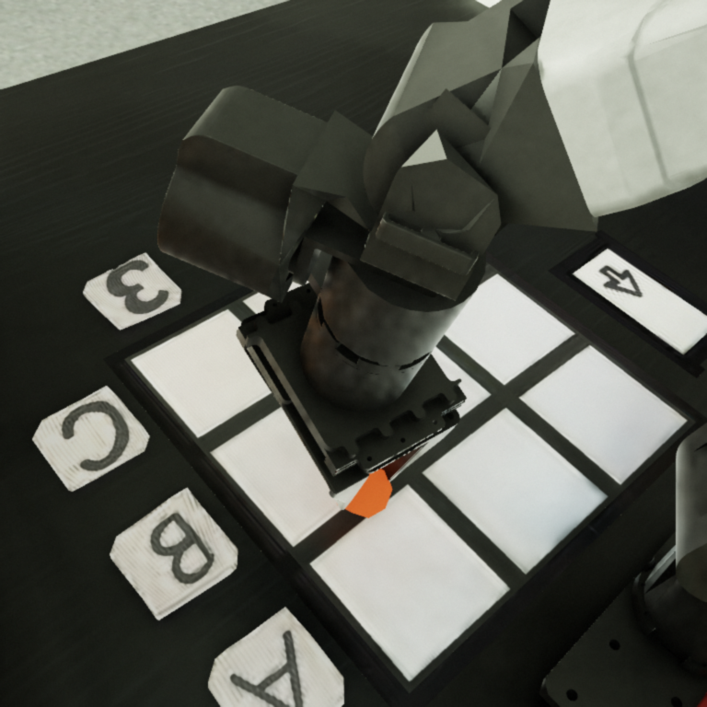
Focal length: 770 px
(1) Is the label located at (127,295) more than 300mm from where the picture was taken? Format: JSON
Solution: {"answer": true}
(2) Is point (9,153) more than 430mm from where the picture was taken? Format: JSON
Solution: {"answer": true}
(3) Is point (673,20) more than 430mm from where the picture was taken? Format: JSON
Solution: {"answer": false}
